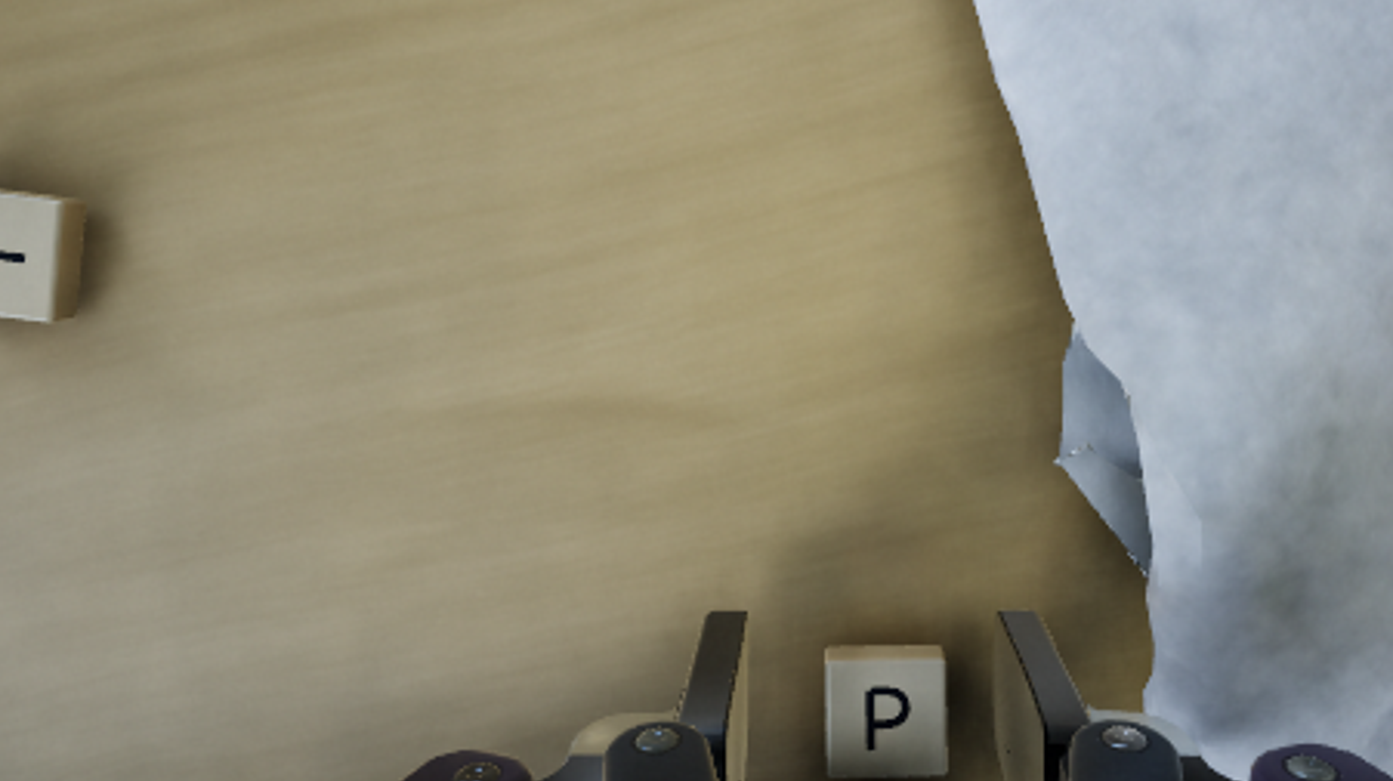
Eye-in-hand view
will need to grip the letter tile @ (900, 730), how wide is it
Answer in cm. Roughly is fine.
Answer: 2cm
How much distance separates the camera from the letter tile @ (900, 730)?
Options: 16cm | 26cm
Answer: 16cm
